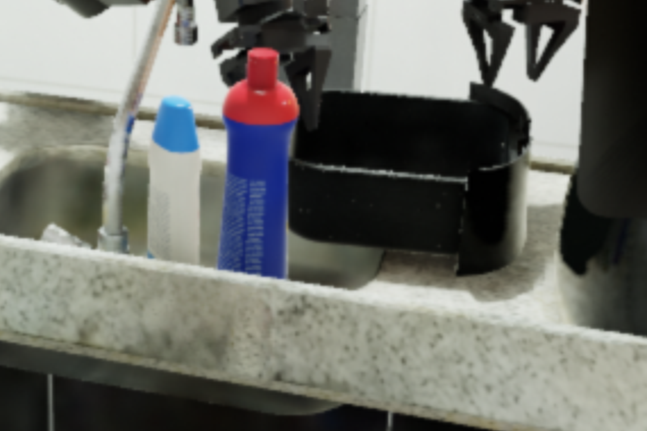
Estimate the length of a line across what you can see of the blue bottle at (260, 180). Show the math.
Actual size ≈ 5.4 cm
Edge pixels: (224, 179), (287, 181)
Size in pixels = √((287 − 224)² + (181 − 179)²) = 63 px
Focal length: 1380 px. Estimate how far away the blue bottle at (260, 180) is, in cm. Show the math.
Depth = focal length × actual size / size in pixels = 1380 × 5.4 / 63 = 118.3 cm
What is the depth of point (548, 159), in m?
1.534
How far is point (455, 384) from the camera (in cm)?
108.5
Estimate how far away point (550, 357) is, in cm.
104.9
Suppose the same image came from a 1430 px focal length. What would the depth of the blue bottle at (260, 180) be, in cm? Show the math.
Depth = focal length × actual size / size in pixels = 1430 × 5.4 / 63 = 122.6 cm
